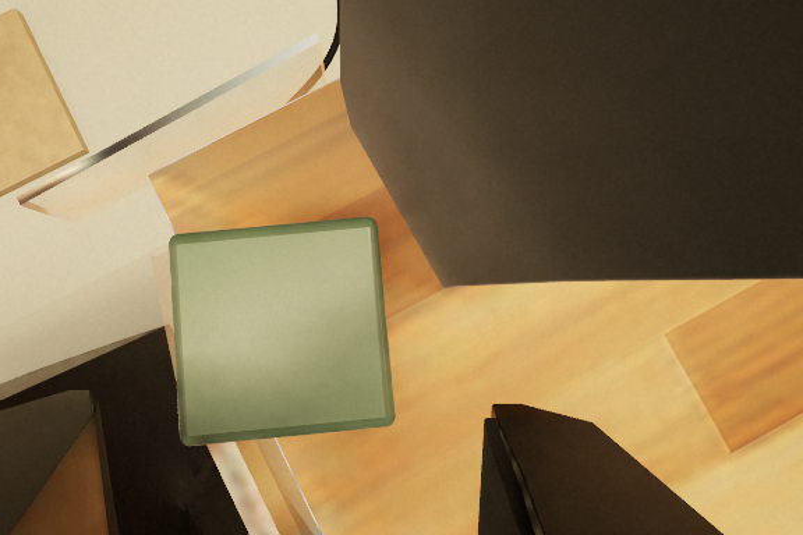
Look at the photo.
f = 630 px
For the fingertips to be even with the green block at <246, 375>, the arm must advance 1.5 centimetres.
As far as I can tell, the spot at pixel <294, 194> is 14.3 centimetres from the camera.
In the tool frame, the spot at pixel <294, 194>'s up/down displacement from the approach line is 1.4 centimetres up.
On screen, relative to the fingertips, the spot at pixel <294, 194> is higher.
